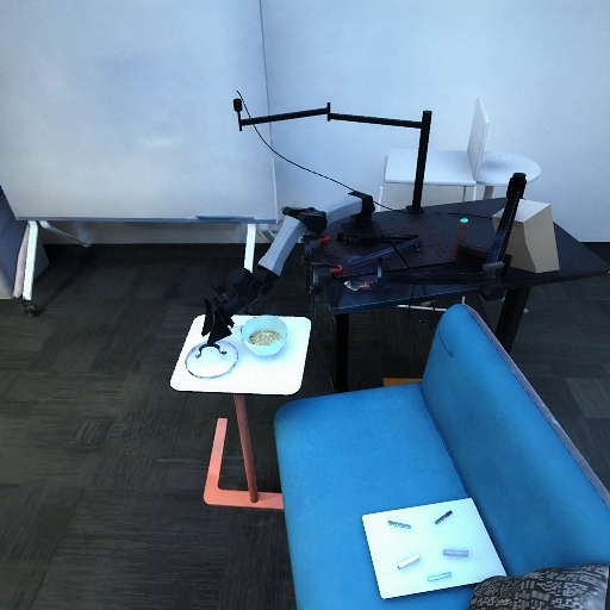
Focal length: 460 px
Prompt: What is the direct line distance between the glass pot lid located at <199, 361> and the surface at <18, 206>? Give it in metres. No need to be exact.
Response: 1.9

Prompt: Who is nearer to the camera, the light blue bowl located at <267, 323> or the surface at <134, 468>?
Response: light blue bowl located at <267, 323>

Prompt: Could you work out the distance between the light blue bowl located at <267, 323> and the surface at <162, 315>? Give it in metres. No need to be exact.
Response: 1.3

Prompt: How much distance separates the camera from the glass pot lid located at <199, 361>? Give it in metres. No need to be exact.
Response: 1.4

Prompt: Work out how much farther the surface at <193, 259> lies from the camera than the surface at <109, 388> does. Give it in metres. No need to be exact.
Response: 0.9

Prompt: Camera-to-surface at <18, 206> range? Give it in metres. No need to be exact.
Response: 2.6

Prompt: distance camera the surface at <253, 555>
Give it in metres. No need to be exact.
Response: 1.6

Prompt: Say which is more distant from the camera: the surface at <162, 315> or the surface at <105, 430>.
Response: surface at <162, 315>

